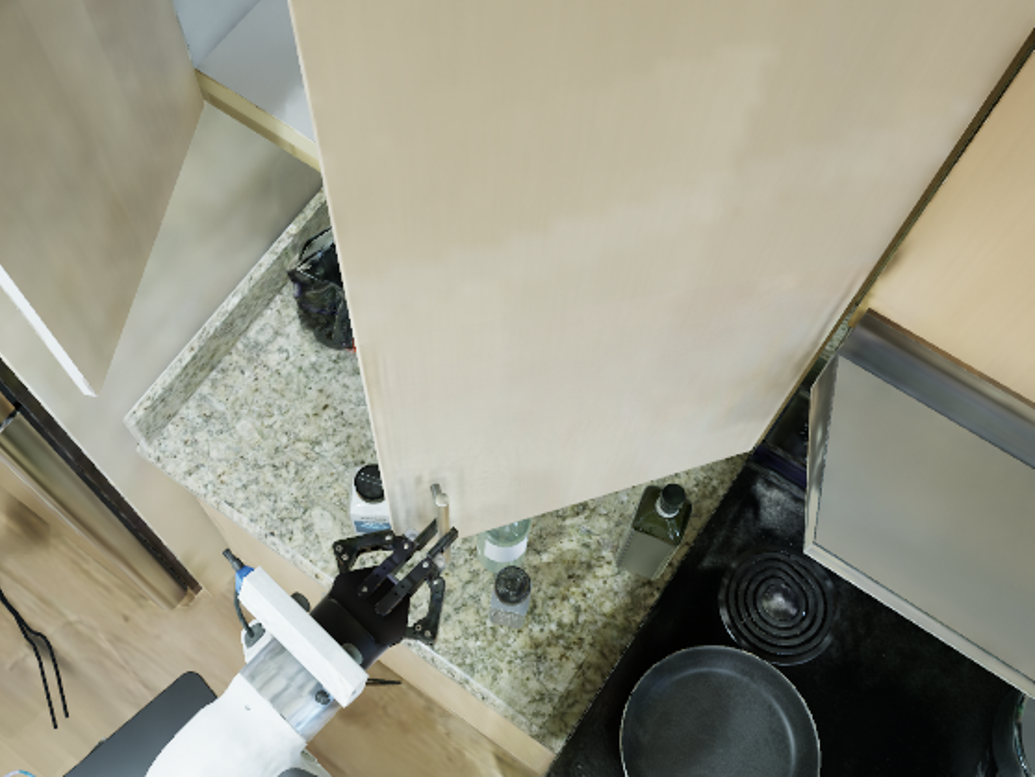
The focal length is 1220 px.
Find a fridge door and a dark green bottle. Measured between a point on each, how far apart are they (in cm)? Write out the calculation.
Fridge door: at (34, 466), depth ≈ 178.8 cm
Dark green bottle: at (637, 549), depth ≈ 176.6 cm
Gap across the image ≈ 88.5 cm
Depth gap = 178.8 - 176.6 = 2.2 cm
Straight-line distance = sqrt(gap across the image^2 + depth gap^2) = sqrt(88.5^2 + 2.2^2) = 88.5 cm
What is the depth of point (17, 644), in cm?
275.9
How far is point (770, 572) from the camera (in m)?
1.82
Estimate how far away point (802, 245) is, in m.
0.86
